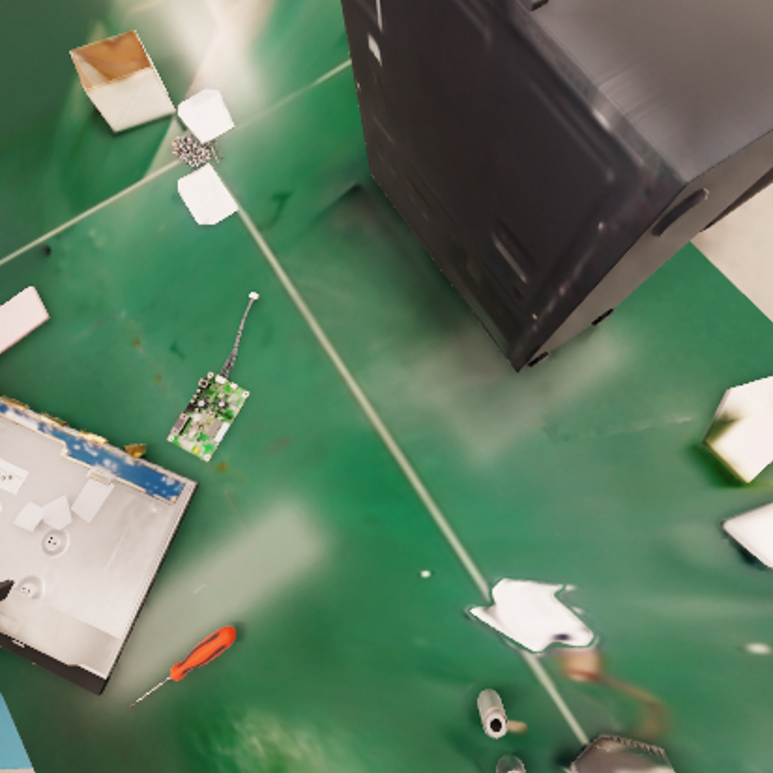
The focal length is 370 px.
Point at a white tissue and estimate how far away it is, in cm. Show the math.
Position in the image: (521, 611)
Endpoints: (496, 587), (587, 643)
Size in the image = √((587 − 496)² + (643 − 587)²) = 107 px
Real size ≈ 13.4 cm
Depth = focal length × real size ÷ size in the image = 370 × 13.4 ÷ 107 = 46.3 cm
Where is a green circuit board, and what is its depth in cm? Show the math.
Position in the image: (204, 420)
Endpoints: (187, 451), (228, 381)
Size in the image = √((228 − 187)² + (451 − 381)²) = 81 px
Real size ≈ 11.4 cm
Depth = focal length × real size ÷ size in the image = 370 × 11.4 ÷ 81 = 52.1 cm
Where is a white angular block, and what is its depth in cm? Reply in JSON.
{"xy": [747, 425], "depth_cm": 51.5}
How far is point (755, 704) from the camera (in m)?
0.463
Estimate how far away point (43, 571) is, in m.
0.500
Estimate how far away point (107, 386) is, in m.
0.558
